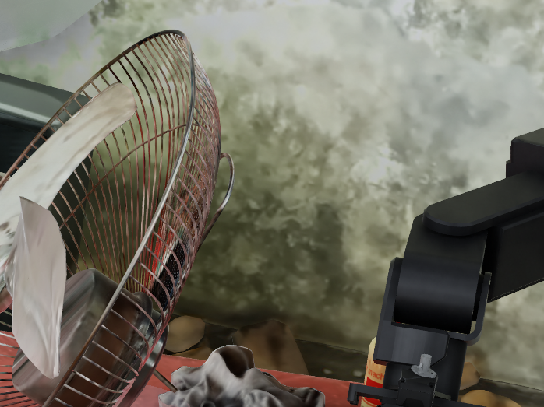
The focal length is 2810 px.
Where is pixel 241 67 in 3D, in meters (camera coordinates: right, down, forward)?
(-0.042, -0.191, 3.941)

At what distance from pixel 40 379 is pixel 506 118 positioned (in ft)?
6.422

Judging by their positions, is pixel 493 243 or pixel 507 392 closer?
pixel 493 243

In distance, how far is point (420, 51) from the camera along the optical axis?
3.877 metres

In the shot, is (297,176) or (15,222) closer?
(15,222)

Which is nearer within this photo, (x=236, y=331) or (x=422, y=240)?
(x=422, y=240)

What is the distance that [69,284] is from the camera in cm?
206.6

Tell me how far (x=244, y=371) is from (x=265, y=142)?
1.578m

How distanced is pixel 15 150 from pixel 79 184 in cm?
12.5

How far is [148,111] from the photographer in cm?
399.5

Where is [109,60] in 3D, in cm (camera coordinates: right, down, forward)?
(-23.0, -20.3, 398.0)

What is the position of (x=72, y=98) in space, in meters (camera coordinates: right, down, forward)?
(-0.156, -0.082, 2.197)

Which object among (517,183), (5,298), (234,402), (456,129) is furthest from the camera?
(456,129)

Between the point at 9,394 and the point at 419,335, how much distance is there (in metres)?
0.494

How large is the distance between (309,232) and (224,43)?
11.83 inches

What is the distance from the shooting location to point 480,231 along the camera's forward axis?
2130 mm

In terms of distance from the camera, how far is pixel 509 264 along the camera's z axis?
2160 mm

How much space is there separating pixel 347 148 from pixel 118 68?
0.346 m

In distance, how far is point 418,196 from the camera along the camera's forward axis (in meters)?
3.953

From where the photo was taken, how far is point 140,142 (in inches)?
158.02

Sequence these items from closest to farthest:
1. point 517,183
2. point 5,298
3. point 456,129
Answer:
1. point 5,298
2. point 517,183
3. point 456,129

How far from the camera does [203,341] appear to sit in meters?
4.030

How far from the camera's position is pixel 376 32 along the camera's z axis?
152.81 inches
